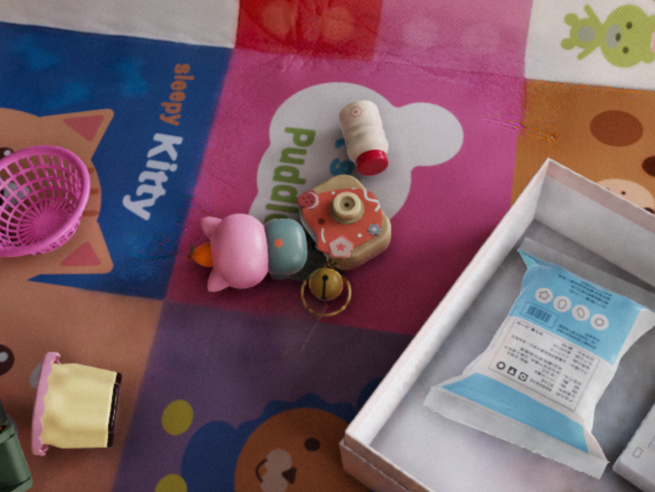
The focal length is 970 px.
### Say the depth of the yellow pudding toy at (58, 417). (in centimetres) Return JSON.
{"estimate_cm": 51.7}

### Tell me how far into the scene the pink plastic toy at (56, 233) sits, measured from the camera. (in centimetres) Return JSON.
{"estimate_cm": 57.6}

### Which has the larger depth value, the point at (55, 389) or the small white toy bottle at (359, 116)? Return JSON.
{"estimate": "small white toy bottle at (359, 116)"}

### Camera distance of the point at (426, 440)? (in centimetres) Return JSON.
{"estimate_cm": 54.0}

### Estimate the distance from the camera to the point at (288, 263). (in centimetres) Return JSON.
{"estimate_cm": 57.6}

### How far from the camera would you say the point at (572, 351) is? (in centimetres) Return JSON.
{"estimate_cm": 50.9}

